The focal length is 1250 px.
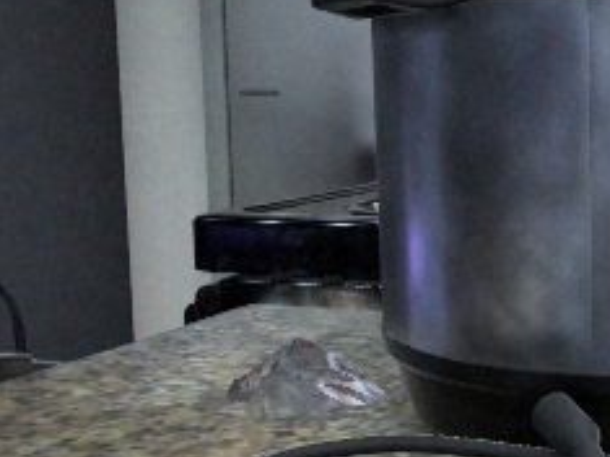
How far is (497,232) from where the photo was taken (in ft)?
1.480

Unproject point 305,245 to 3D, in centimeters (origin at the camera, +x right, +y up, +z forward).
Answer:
(0.1, -1.2, 87.7)

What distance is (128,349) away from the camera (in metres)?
0.748

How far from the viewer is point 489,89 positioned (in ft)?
1.469

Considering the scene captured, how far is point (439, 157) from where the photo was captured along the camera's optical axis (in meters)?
0.470

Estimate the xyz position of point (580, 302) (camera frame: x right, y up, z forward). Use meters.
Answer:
(0.096, -0.026, 0.434)

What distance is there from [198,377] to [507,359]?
0.815 ft

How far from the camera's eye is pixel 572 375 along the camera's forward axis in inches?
17.21

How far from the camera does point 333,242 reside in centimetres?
86.6

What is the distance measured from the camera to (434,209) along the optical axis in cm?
47.5

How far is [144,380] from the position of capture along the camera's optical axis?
66.5 cm
